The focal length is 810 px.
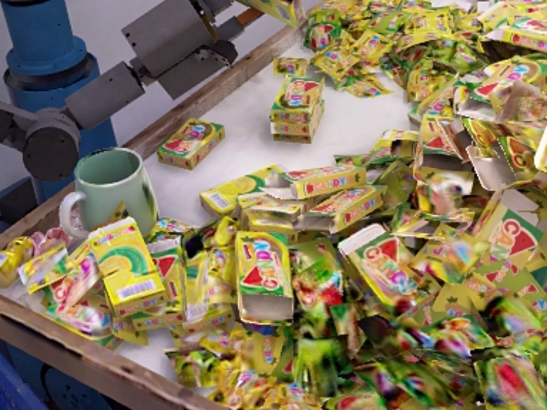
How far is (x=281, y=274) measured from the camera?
84.8 centimetres

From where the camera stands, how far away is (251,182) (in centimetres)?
104.6

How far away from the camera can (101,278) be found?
88.3 centimetres

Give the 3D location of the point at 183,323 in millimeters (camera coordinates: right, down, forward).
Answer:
(-95, 125, 855)

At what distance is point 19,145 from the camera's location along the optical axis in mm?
882

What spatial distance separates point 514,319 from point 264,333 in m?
0.254

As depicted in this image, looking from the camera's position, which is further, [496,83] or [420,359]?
[496,83]

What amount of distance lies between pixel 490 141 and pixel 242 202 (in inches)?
12.14

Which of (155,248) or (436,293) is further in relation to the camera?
(155,248)

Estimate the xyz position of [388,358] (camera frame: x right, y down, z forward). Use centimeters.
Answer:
(10.9, 14.6, 76.7)

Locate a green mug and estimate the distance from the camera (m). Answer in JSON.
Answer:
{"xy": [107, 180], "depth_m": 1.011}

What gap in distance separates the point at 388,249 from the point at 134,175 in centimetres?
30.6

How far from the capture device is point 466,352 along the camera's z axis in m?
0.751

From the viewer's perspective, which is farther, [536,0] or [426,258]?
[536,0]

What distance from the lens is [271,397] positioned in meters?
0.764

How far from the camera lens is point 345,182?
95.1 centimetres

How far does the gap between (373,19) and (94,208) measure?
64.3cm

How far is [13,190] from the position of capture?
67.39 inches
